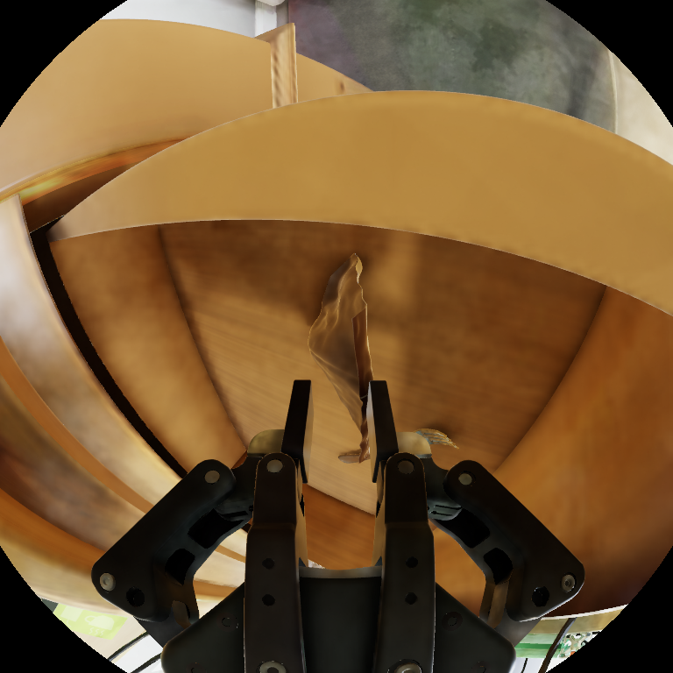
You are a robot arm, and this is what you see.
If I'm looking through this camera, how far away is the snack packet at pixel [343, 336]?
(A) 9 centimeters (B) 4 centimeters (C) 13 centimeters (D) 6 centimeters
C
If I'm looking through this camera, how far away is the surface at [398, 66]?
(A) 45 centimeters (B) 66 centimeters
A
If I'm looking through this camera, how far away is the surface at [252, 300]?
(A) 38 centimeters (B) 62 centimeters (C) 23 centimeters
C
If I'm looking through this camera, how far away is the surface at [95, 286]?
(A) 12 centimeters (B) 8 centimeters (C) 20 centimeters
C
